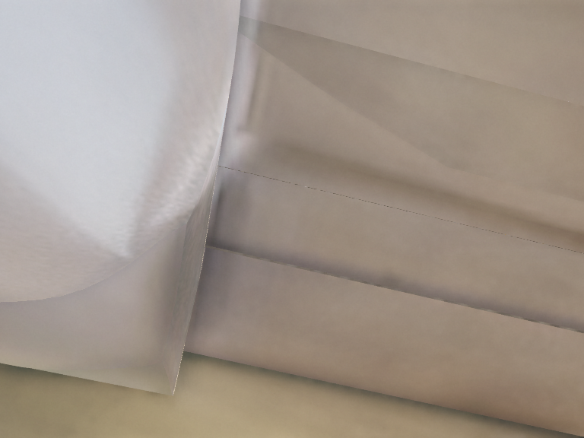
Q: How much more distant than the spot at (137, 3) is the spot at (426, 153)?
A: 4.4 cm
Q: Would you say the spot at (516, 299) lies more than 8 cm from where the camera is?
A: Yep
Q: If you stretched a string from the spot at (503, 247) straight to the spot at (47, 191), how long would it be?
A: 10.0 cm
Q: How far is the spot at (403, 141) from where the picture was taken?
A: 11.6 cm
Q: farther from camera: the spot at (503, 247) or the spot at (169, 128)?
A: The spot at (503, 247)
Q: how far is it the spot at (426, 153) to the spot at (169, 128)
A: 5.6 cm
